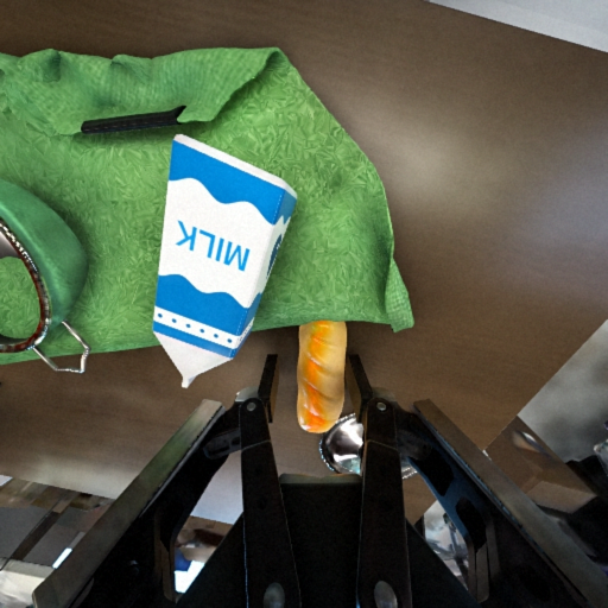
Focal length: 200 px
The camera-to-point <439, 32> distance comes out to 3 inches.
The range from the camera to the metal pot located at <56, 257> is 4 inches.
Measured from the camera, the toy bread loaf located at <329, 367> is 5 inches away.
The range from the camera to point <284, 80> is 3 inches.
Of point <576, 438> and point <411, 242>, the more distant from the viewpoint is point <576, 438>.
